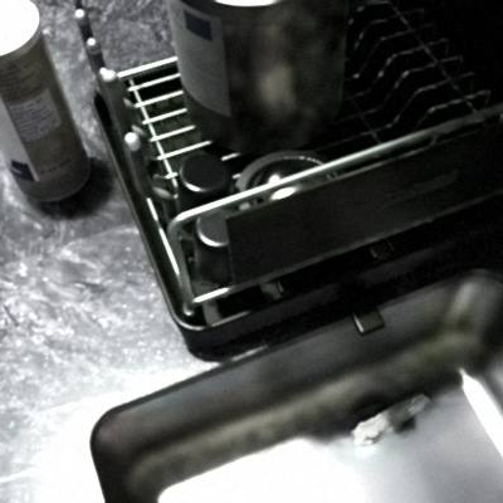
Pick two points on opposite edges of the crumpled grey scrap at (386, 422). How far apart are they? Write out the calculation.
Physical span ≈ 9.0 cm
Opposite edges: (354, 440), (429, 399)
Span in the image = sqrt((429 - 354)^2 + (440 - 399)^2) = 85 px
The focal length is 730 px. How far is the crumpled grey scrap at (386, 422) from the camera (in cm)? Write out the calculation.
Depth = focal length * physical span / span in the image = 730 * 9.0 / 85 = 77.3 cm
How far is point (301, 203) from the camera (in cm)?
52.0
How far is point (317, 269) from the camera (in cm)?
64.4
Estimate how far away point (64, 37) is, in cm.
84.4
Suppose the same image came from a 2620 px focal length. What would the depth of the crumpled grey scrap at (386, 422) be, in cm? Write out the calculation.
Depth = focal length * physical span / span in the image = 2620 * 9.0 / 85 = 277.4 cm
